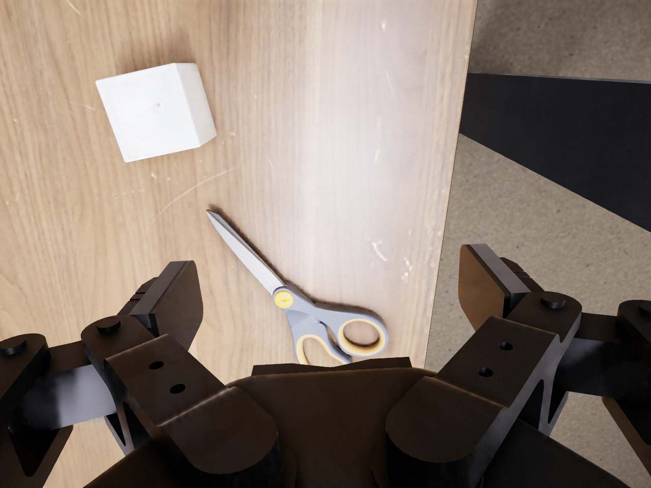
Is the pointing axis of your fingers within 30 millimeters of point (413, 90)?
no

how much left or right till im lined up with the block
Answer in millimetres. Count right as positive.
-102

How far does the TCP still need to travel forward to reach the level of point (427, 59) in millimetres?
219

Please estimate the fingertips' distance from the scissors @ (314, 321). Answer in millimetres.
253

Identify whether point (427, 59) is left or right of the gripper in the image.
right

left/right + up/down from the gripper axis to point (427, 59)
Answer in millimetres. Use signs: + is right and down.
(76, -72)

